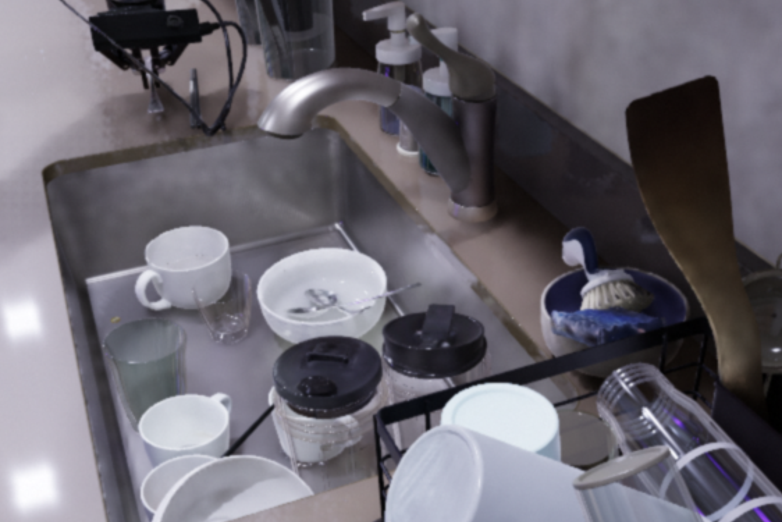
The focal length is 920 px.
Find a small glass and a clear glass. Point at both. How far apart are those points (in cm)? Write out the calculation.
Small glass: at (227, 309), depth ≈ 113.9 cm
Clear glass: at (128, 347), depth ≈ 102.6 cm
Difference in the image plane ≈ 9.8 cm
Depth difference = 113.9 − 102.6 = 11.3 cm
Total distance = √(difference in the image plane² + depth difference²) = √(9.8² + 11.3²) = 15.0 cm
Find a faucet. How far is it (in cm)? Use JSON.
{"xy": [473, 117], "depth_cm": 96.7}
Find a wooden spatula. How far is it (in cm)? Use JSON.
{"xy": [665, 180], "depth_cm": 58.1}
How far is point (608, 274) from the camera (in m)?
0.81
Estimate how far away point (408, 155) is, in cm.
117.8
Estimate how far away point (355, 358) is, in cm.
80.9
